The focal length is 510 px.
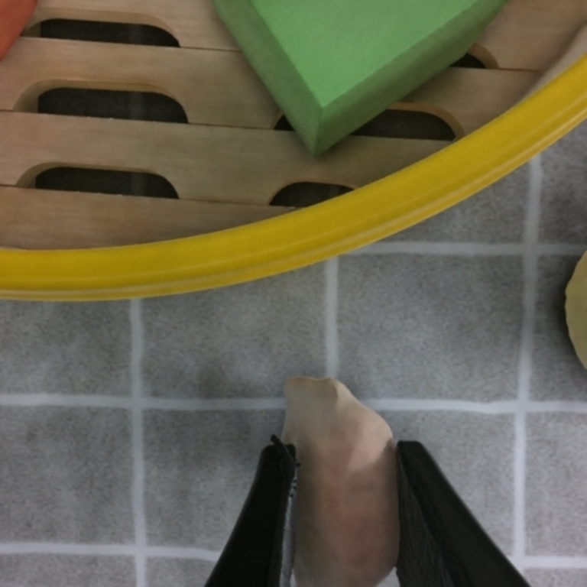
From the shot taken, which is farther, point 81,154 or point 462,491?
point 462,491

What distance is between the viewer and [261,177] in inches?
3.86

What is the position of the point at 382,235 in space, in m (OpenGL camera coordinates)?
(0.011, 0.007, -0.066)

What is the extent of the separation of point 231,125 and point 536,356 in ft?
0.295

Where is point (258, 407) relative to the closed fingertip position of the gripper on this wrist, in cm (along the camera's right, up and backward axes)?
(-1.9, 0.9, -1.9)

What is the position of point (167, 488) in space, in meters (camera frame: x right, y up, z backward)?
(-0.032, -0.048, -0.128)

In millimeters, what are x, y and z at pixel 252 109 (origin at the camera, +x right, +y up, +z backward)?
(-8, 35, -97)

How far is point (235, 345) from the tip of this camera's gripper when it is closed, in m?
0.039

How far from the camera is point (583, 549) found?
0.128m

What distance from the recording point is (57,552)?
0.434 ft

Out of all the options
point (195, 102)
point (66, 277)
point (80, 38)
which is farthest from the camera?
point (80, 38)

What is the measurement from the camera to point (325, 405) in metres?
0.102

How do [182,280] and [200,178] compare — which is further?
[200,178]

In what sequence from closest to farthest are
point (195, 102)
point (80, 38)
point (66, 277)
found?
1. point (66, 277)
2. point (195, 102)
3. point (80, 38)

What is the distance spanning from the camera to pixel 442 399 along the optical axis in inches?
5.02

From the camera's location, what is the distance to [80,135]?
98 millimetres

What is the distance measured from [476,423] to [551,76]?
3.17 inches

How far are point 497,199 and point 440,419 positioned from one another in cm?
5.5

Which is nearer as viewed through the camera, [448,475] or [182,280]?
[182,280]

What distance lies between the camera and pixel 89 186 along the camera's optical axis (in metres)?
0.124

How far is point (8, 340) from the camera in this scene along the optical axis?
12.7cm

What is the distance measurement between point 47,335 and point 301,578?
81 mm

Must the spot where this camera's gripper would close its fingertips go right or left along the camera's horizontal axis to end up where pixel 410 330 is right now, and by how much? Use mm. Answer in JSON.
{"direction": "right", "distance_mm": 18}

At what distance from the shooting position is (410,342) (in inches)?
4.97

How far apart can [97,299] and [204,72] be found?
5.2cm

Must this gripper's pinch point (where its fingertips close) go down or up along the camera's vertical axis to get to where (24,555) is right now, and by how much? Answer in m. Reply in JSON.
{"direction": "down", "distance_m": 0.030}

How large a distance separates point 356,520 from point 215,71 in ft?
0.285
